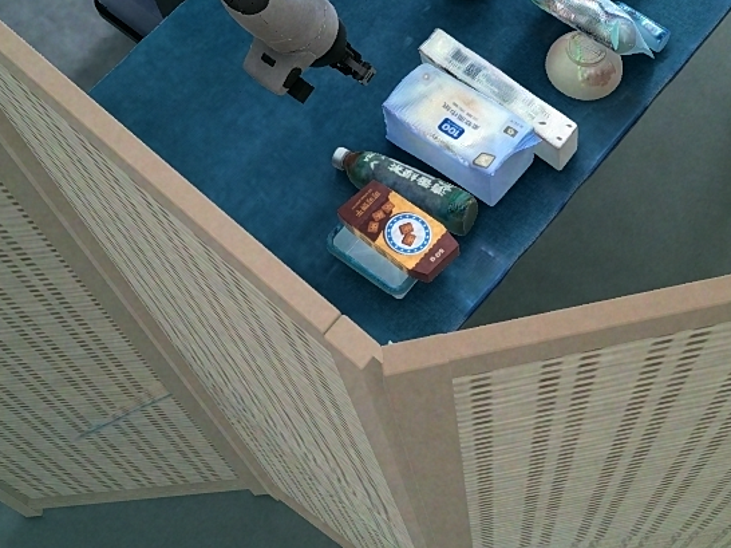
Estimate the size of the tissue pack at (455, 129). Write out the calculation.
Actual size ≈ 21.8 cm
Opposite edges: (394, 89), (522, 172)
Size in pixels = √((522 - 394)² + (172 - 89)²) = 153 px
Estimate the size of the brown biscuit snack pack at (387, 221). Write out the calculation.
Actual size ≈ 16.3 cm
Opposite edges: (353, 196), (446, 266)
Size in pixels = √((446 - 353)² + (266 - 196)²) = 116 px
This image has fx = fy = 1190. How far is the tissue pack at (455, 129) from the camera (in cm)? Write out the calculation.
Depth = focal length × actual size / size in pixels = 1190 × 21.8 / 153 = 169.6 cm
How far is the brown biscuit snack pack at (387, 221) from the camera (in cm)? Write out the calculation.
Depth = focal length × actual size / size in pixels = 1190 × 16.3 / 116 = 167.2 cm
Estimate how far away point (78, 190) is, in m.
1.093
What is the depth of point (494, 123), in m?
1.671
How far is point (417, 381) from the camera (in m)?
0.629
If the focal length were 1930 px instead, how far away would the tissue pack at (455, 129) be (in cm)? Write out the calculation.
Depth = focal length × actual size / size in pixels = 1930 × 21.8 / 153 = 275.0 cm
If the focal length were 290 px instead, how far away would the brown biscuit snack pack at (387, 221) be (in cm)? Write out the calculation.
Depth = focal length × actual size / size in pixels = 290 × 16.3 / 116 = 40.8 cm
